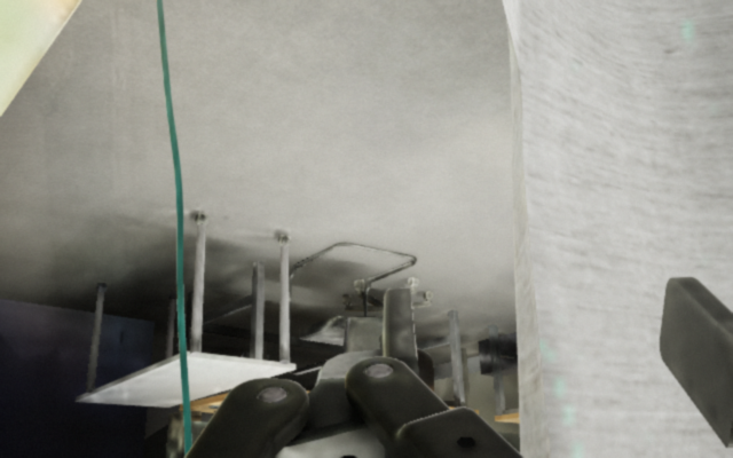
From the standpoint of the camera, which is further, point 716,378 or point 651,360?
point 651,360

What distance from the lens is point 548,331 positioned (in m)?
0.194

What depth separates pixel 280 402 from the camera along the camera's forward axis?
0.378ft

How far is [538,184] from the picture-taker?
0.690 feet

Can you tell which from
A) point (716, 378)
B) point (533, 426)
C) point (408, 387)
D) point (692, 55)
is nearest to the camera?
point (408, 387)

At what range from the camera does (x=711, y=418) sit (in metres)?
0.140

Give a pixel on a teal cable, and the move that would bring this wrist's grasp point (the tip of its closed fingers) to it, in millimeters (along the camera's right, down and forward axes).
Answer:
[183,364], offset (-198, 96, 426)

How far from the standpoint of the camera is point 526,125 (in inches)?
8.42

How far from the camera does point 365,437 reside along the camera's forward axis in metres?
0.119

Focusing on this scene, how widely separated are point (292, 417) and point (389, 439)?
17mm

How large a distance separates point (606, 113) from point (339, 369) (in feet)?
0.502

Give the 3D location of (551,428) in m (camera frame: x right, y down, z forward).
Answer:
(0.049, 0.053, 0.186)

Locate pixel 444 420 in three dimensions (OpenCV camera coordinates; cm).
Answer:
(1.1, 2.7, 9.9)

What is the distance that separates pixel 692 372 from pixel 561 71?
117 millimetres

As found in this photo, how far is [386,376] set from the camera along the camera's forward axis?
0.120 metres

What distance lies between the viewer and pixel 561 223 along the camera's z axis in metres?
0.210

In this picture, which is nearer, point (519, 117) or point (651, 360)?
point (519, 117)
